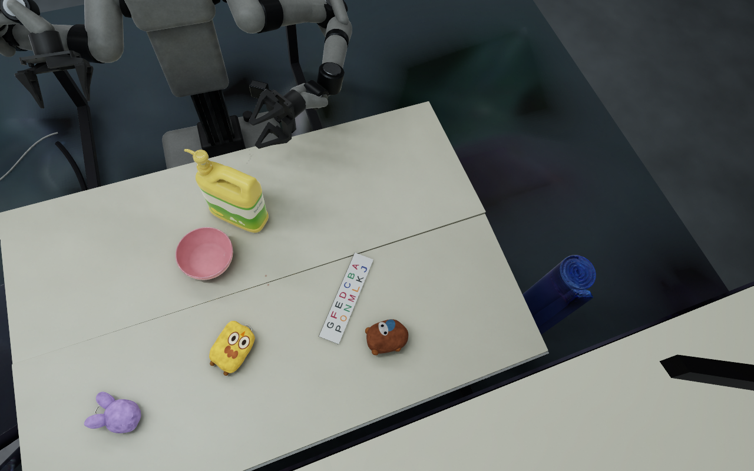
The yellow bottle — depth?
Depth: 1197 mm.
How wide is the pink bowl?
I'd say 132 mm.
Which is closer: the purple plush toy at pixel (128,410), the pink bowl?
The purple plush toy, I think.
Please work out how wide the brown plush toy at pixel (380,343) is.
The brown plush toy at pixel (380,343): about 98 mm.
